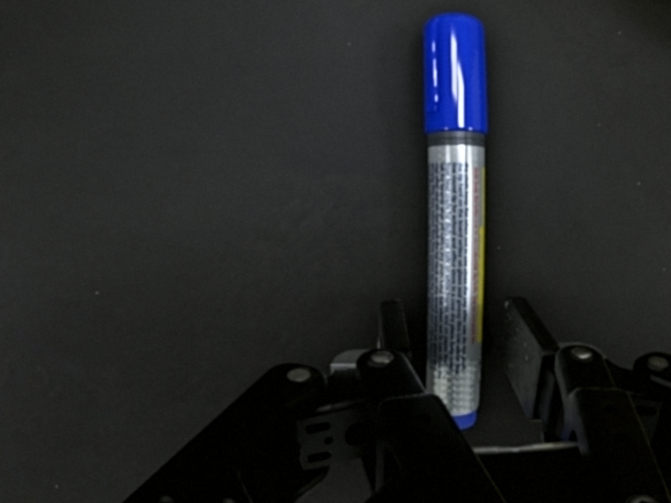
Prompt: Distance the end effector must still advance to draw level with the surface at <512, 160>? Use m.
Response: 0.020 meters ahead.

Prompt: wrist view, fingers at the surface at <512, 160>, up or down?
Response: The gripper should go up.

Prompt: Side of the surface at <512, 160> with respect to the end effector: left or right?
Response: Right.

